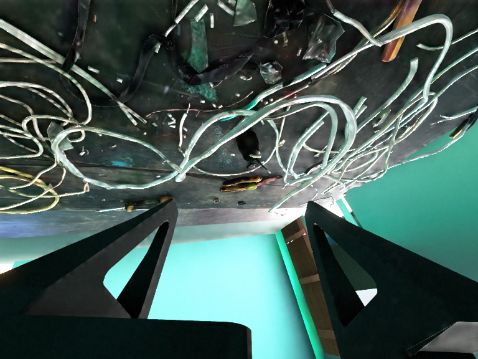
### You're trying to reach the crumpled clear film at (319, 46). Move left or right?
Should be right.

### Which way to the white cable at (258, 116) from the tool tip, left or right?
Right!

### Sideways adjustment for the black cylindrical component at (248, 149) (inches)?
I'd say 0.4 inches to the right.

### Is the spot at (93, 4) right of the gripper or left of it?
Left, I think.

